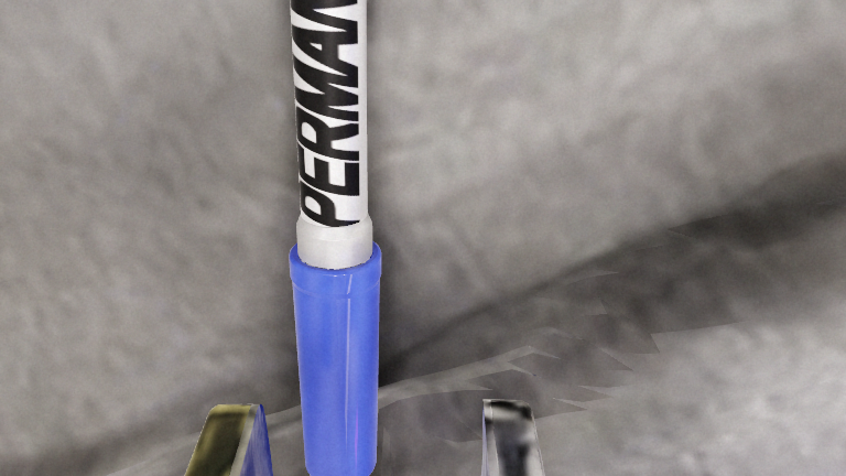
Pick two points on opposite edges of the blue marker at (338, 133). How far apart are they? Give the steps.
Physical size ≈ 1.1 cm
Endpoints: (296, 135), (366, 133)
Apparent size = √((366 - 296)² + (135 - 133)²) = 70 px
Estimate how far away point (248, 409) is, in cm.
10.5
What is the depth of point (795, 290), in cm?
11.2
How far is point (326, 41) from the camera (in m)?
0.101
